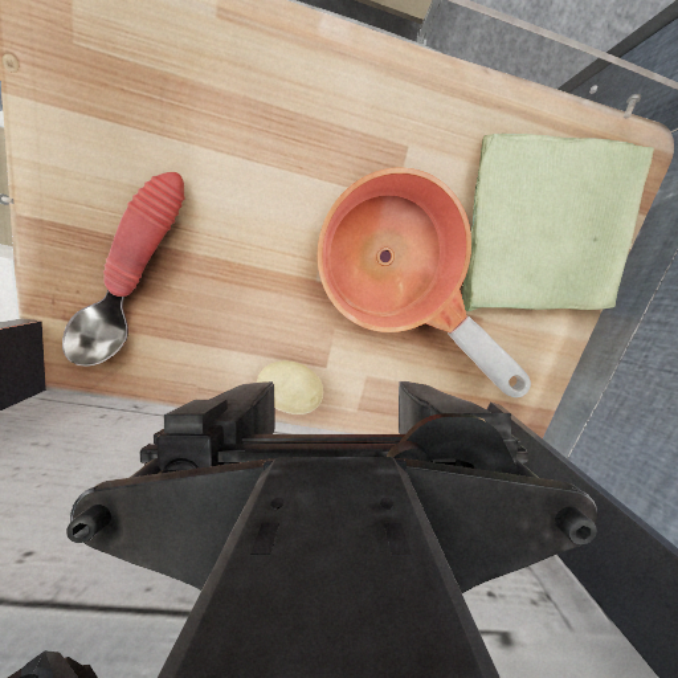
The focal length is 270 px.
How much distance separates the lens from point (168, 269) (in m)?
0.167

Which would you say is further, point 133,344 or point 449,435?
point 133,344

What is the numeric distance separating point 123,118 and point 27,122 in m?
0.050

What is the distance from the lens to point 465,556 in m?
0.051

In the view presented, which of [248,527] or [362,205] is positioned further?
[362,205]

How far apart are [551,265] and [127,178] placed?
0.851ft

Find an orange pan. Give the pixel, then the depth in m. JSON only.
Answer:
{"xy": [399, 217], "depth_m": 0.166}

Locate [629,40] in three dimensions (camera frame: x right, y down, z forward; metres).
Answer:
(0.273, -0.280, 0.250)

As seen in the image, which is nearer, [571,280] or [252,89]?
[252,89]

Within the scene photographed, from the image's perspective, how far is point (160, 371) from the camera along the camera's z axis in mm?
184

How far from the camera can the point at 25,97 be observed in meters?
0.140

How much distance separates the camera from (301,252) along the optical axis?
0.170 meters

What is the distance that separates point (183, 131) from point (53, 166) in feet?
0.247

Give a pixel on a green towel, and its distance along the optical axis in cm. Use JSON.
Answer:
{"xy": [546, 217], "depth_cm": 16.1}

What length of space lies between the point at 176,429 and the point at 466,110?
0.702 feet

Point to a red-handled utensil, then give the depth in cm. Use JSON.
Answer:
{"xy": [160, 193], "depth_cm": 14.4}

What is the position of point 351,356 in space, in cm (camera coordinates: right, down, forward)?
(0.9, 1.3, 19.1)

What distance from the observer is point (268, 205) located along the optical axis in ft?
0.531

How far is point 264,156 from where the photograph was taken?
155 mm

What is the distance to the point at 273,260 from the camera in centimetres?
17.0

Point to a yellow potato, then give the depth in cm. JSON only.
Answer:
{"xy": [294, 387], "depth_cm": 16.1}
